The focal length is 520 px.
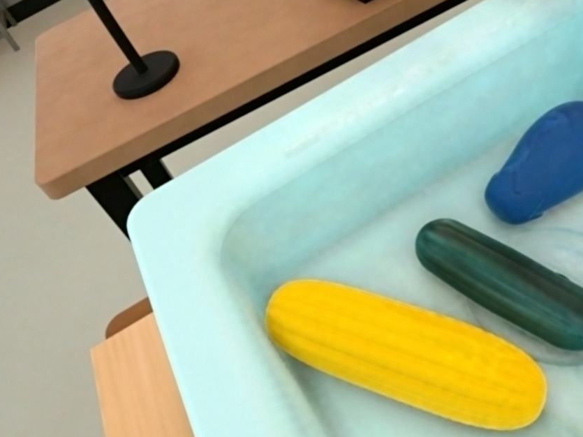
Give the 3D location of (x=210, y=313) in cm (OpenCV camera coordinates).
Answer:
(-2.6, 3.0, 16.7)

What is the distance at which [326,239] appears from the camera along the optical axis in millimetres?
238

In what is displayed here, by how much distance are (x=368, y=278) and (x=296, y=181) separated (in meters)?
0.05

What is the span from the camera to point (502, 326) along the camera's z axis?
0.19m

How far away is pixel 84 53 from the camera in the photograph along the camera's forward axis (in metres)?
0.62

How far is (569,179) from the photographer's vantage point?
7.97 inches

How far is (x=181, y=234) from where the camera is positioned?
0.20 metres

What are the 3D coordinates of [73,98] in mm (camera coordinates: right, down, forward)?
(-230, -127, 542)

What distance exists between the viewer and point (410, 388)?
0.17 m

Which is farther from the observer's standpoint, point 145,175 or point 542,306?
point 145,175

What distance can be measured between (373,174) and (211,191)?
0.234 feet

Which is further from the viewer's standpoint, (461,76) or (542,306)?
(461,76)

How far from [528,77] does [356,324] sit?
0.14m

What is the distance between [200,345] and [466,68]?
154 millimetres

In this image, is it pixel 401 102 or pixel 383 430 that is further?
pixel 401 102

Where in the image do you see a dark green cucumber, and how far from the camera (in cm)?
[498,287], 18.2 cm

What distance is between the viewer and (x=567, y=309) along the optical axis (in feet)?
0.55

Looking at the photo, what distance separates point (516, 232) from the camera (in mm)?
218
